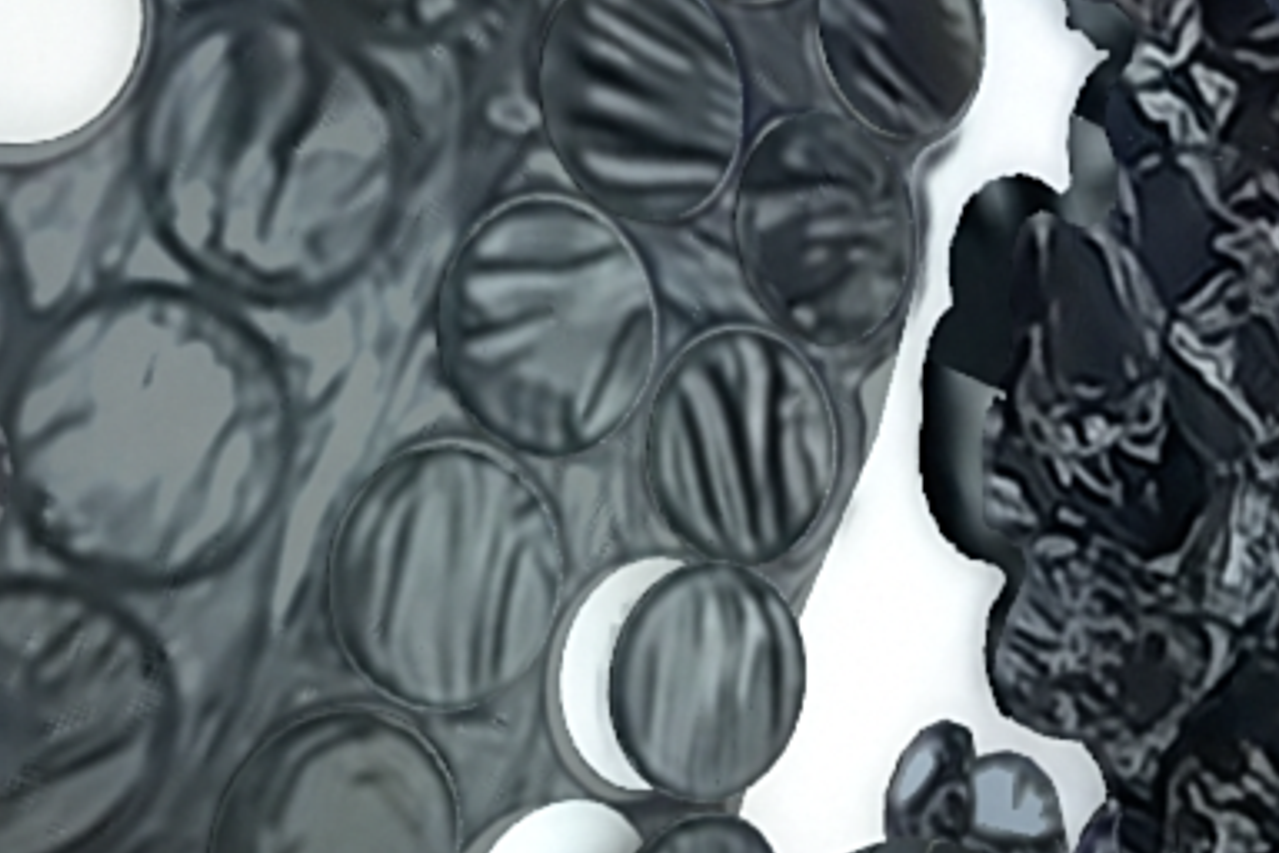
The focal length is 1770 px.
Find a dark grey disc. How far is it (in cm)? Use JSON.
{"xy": [731, 654], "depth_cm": 28.9}
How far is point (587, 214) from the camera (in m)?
0.273
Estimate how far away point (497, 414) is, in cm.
26.5
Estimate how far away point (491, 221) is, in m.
0.263
